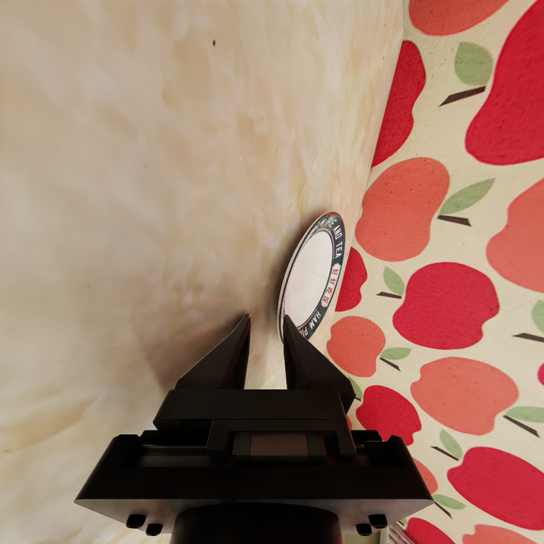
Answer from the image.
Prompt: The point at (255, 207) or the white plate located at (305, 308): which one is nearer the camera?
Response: It's the point at (255, 207).

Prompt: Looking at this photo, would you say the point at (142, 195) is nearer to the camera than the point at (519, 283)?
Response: yes

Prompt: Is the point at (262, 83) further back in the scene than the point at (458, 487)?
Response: no

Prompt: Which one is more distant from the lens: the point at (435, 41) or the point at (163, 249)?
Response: The point at (435, 41) sits farther back.

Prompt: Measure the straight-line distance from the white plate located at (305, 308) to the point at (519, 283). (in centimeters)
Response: 34.0 cm or so.

